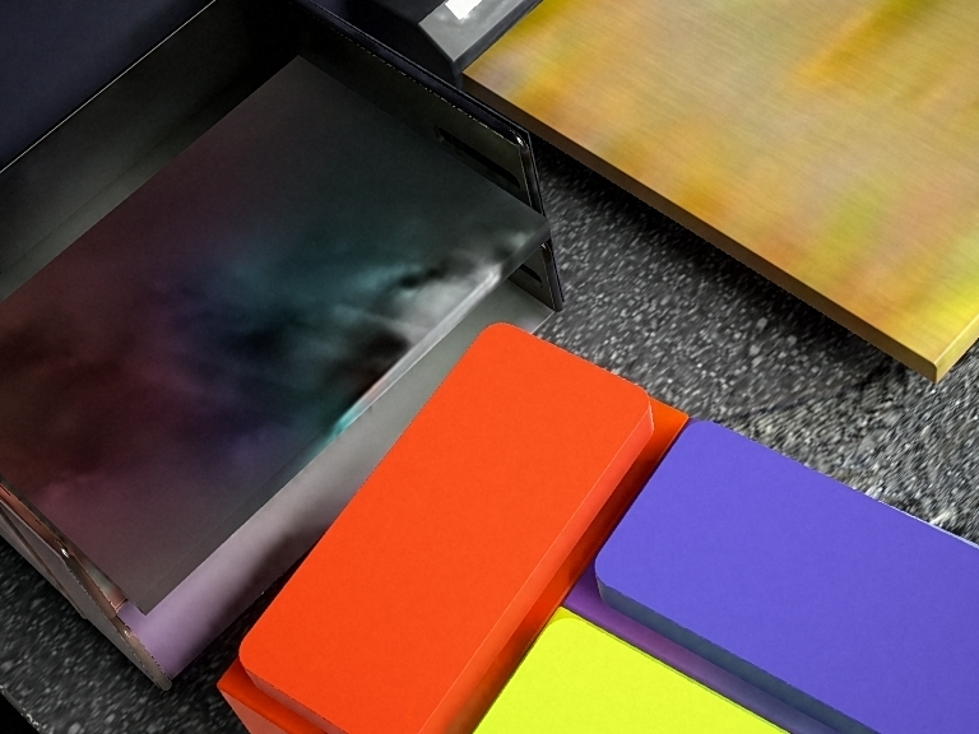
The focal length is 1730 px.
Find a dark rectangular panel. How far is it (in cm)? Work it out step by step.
Location: (217, 288)
Endpoints: (26, 502), (420, 135)
Size in pixels = √((420 - 26)² + (502 - 135)²) = 538 px
Actual size ≈ 25.6 cm
Distance = focal length × actual size / size in pixels = 1730 × 25.6 / 538 = 82.3 cm
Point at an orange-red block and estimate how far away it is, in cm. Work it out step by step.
Location: (495, 492)
Endpoints: (357, 492), (543, 628)
Size in pixels = √((543 - 357)² + (628 - 492)²) = 230 px
Actual size ≈ 9.0 cm
Distance = focal length × actual size / size in pixels = 1730 × 9.0 / 230 = 67.7 cm
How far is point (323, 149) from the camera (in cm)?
85.5
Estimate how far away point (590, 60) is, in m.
0.914
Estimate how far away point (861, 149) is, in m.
0.853
